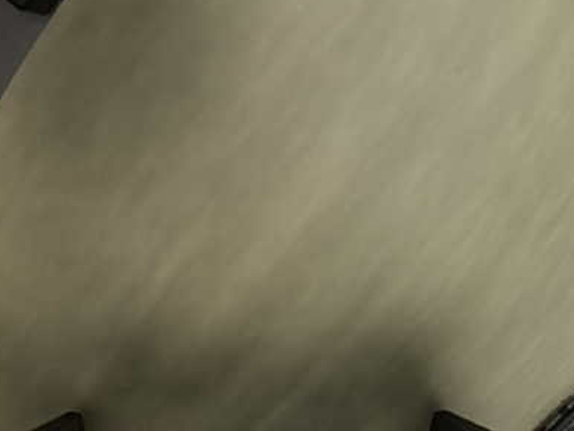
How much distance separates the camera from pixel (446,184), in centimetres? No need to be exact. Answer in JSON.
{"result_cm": 9}
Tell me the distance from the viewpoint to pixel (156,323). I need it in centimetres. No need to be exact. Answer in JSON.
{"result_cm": 9}
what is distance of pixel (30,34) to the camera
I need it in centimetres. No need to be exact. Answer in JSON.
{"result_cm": 57}
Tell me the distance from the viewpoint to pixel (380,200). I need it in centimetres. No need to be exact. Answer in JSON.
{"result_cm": 9}
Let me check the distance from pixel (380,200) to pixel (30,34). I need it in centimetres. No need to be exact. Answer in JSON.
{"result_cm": 64}
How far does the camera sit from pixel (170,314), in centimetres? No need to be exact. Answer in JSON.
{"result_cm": 9}
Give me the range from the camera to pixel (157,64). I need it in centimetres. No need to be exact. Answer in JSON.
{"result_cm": 8}
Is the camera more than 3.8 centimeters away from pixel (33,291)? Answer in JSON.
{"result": true}
